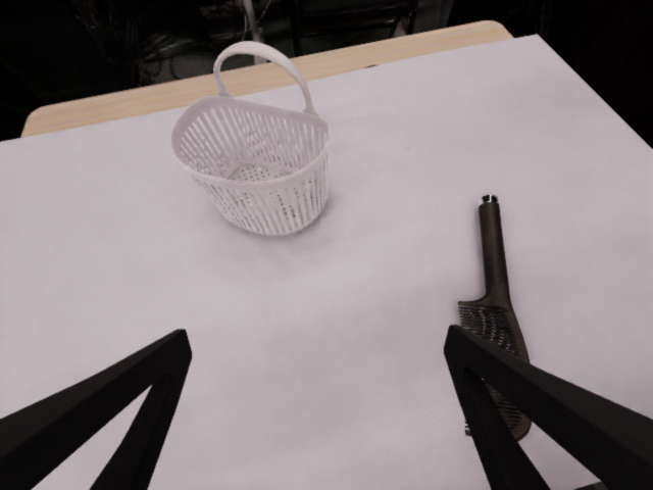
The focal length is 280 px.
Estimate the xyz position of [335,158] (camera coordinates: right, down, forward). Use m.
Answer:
(0.011, -0.106, 0.342)

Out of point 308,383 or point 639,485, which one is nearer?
point 639,485

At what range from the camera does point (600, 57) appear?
104.9 centimetres

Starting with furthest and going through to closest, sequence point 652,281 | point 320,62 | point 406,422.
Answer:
point 320,62
point 652,281
point 406,422

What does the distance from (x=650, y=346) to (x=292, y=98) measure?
18.20 inches

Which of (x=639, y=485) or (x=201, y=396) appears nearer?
(x=639, y=485)

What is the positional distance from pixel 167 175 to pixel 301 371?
0.927ft

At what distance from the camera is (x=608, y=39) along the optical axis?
3.366 feet

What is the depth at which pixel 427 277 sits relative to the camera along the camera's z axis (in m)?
0.272

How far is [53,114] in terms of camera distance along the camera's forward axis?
1.442 ft

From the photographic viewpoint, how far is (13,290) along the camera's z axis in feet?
0.947

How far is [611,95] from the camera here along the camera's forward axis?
97.2cm

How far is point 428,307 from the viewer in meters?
0.260

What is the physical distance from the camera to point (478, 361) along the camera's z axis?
0.285ft

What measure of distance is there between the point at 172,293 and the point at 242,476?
0.558 feet

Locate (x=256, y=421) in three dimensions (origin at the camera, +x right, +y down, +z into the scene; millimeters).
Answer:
(-57, 144, 228)

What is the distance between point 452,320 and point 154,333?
0.278 metres

